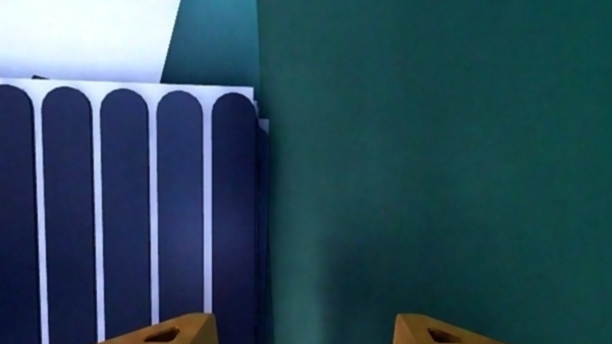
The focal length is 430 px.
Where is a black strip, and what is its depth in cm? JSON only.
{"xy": [236, 164], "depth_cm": 12.3}
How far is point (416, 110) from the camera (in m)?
0.137
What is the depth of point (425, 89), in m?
0.137
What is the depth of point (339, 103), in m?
0.134
